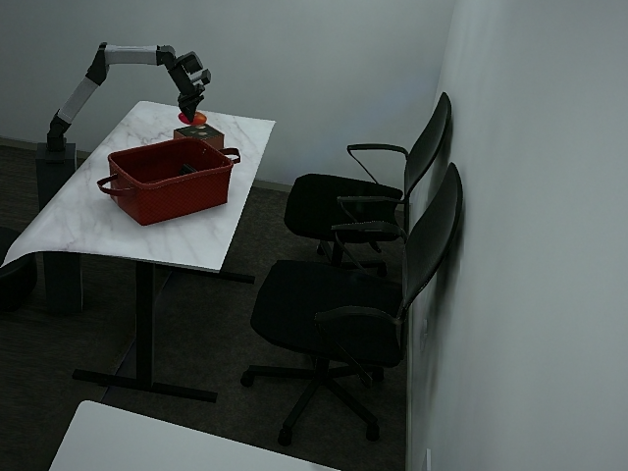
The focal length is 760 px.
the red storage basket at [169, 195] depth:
2.5 m
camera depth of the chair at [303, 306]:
2.7 m
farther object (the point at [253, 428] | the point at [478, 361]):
the point at [253, 428]
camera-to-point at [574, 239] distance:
1.2 m
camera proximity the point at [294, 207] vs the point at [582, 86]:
the point at [582, 86]
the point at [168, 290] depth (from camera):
3.5 m
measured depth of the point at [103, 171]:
2.8 m
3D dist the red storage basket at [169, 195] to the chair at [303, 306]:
0.6 m
